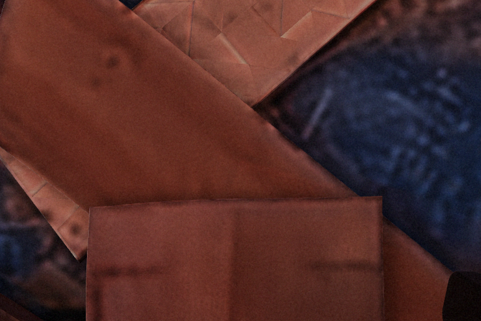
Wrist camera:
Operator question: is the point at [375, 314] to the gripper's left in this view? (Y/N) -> N
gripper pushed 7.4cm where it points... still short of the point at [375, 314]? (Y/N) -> N
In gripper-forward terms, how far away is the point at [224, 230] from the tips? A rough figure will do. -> 4cm
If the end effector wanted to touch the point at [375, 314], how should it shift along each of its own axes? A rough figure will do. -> right: 4cm, down: 3cm, forward: 4cm
